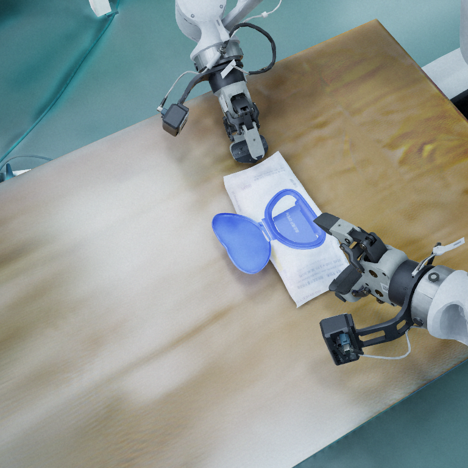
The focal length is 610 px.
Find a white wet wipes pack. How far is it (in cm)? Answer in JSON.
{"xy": [308, 249], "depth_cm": 89.8}
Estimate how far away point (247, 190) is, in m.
0.953
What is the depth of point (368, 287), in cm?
76.7
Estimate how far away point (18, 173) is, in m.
1.804
